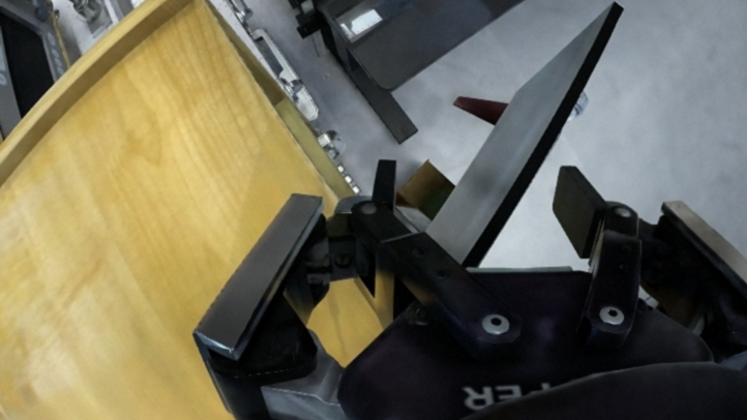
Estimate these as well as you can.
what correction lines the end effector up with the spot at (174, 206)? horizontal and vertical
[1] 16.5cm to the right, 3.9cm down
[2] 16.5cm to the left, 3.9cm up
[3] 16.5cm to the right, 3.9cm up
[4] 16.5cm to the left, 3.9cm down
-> [4] 16.5cm to the left, 3.9cm down
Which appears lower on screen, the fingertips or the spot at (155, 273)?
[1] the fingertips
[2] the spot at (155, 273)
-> [2] the spot at (155, 273)
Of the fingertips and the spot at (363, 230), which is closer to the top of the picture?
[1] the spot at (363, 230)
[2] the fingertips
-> [2] the fingertips
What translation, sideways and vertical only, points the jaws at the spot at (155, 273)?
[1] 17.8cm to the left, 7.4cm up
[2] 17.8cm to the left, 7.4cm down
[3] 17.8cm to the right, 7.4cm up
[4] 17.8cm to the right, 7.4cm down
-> [2] 17.8cm to the left, 7.4cm down
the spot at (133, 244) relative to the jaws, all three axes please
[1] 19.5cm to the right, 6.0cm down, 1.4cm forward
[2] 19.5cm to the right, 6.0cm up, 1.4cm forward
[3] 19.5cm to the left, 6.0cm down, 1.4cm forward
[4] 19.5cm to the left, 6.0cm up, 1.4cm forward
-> [3] 19.5cm to the left, 6.0cm down, 1.4cm forward
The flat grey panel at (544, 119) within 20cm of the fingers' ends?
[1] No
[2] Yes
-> [2] Yes
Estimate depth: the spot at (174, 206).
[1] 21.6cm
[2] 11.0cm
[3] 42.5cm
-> [1] 21.6cm
